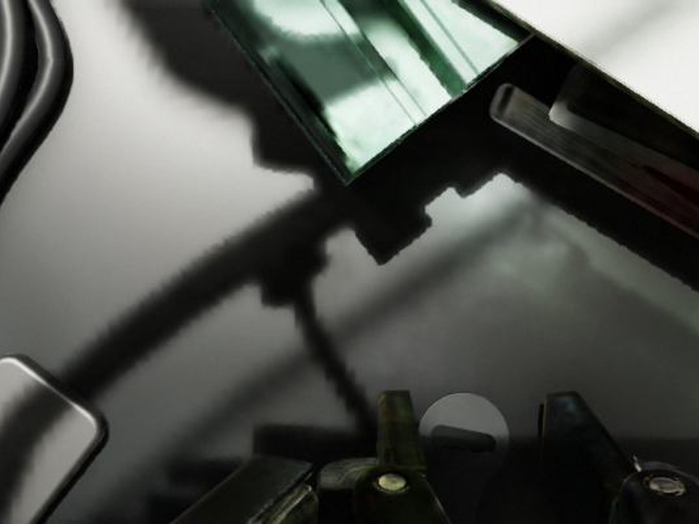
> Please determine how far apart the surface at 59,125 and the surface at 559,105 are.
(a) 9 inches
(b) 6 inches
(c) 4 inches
c
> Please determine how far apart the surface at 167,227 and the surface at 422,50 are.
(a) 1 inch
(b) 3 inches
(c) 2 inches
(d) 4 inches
b
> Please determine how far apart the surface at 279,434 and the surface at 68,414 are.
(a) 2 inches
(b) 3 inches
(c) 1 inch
a
